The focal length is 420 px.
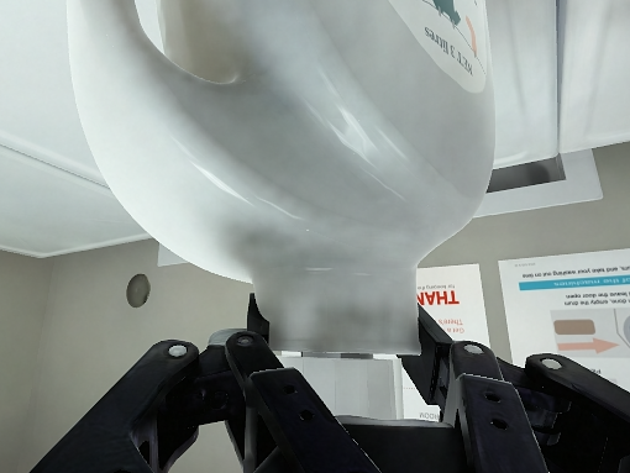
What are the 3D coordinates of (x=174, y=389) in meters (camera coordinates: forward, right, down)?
(0.106, -0.037, 0.040)

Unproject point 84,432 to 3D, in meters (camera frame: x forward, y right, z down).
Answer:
(0.077, -0.045, 0.038)

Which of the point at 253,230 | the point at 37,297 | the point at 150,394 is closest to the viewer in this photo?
the point at 150,394

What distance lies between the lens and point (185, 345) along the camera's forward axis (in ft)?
0.371

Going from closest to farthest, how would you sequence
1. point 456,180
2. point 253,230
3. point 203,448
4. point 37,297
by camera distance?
point 253,230, point 456,180, point 203,448, point 37,297

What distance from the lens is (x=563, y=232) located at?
764mm

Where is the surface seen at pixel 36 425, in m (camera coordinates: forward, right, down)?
(1.232, -0.883, 0.599)

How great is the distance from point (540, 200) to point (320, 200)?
0.767 m

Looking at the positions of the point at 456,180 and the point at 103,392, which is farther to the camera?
the point at 103,392

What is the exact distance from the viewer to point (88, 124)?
12.9 cm

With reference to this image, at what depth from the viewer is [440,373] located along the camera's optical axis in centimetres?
13.5

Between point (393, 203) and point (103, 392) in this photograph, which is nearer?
point (393, 203)

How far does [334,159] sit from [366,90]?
2.2 cm

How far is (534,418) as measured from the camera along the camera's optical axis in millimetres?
125

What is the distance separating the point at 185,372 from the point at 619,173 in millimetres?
837

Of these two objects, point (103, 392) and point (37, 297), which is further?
point (37, 297)

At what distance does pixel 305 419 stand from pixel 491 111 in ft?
0.491

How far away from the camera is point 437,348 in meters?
0.134

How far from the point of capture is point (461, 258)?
821 mm

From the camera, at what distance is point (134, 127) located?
108 mm

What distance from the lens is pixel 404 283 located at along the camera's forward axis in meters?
0.143

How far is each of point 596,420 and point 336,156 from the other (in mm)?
96

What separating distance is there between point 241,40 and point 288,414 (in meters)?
0.114
